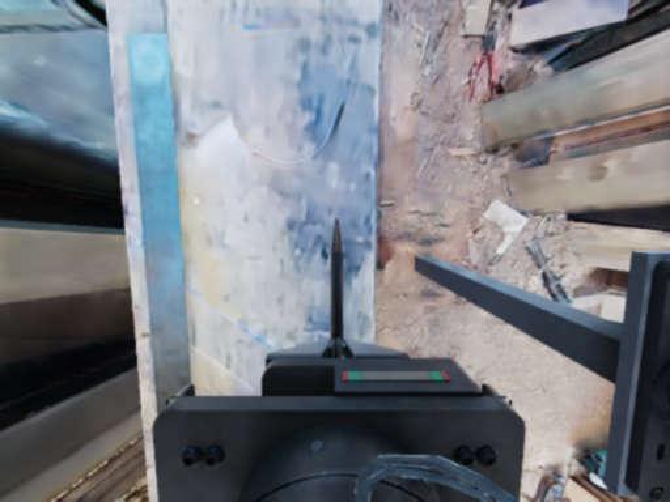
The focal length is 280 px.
Prompt: Camera distance of the short flat wood block seen at 476,26, in mm?
Response: The range from the camera to the short flat wood block seen at 476,26 is 739 millimeters.

Prompt: Camera distance of the black pencil seen at 336,319, in mm?
Response: The range from the camera to the black pencil seen at 336,319 is 170 millimeters.

Prompt: Camera distance of the spot at 492,476, in mm?
Response: The range from the camera to the spot at 492,476 is 79 millimeters.

